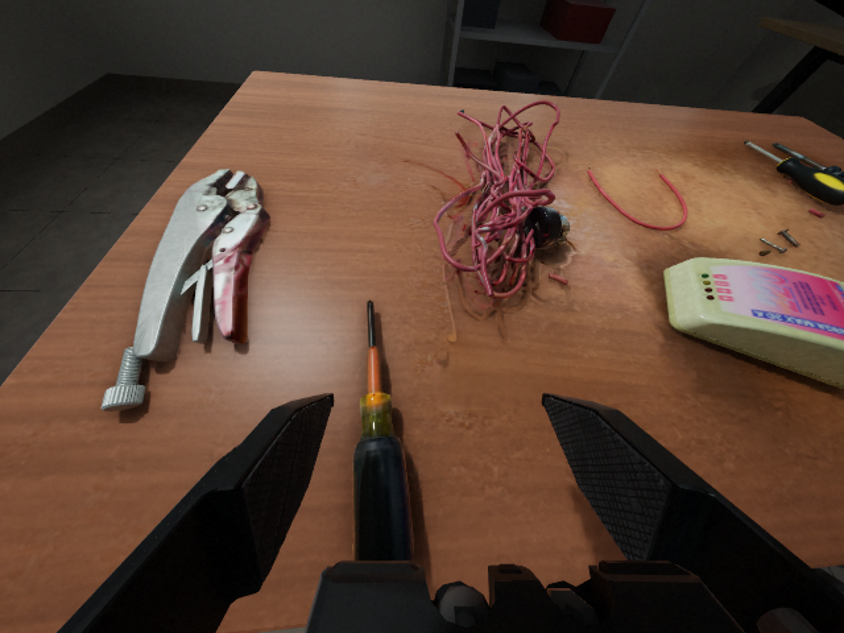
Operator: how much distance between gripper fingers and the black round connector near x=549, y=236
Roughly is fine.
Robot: Approximately 7 in.
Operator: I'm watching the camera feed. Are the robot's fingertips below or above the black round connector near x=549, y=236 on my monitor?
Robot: Below.
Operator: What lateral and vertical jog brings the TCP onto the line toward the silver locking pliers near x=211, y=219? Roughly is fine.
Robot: Left 7 in, up 3 in.
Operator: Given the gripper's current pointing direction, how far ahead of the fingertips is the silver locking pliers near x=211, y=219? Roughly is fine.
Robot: Approximately 5 in.
